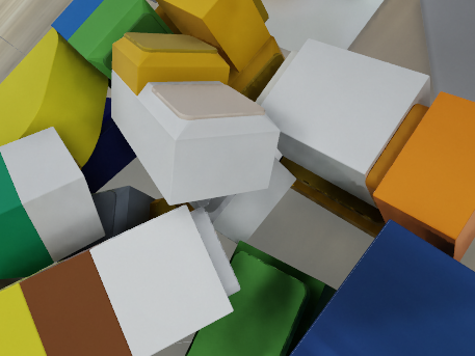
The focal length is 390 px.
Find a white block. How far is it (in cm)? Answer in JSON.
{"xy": [349, 115], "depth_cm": 10.7}
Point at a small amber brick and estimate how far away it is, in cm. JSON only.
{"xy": [238, 31], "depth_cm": 13.8}
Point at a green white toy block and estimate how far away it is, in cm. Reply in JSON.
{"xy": [29, 217], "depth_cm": 11.9}
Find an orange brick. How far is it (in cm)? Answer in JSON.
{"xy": [415, 173], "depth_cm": 9.2}
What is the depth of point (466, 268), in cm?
7.7
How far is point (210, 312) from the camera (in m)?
0.106
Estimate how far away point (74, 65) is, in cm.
16.5
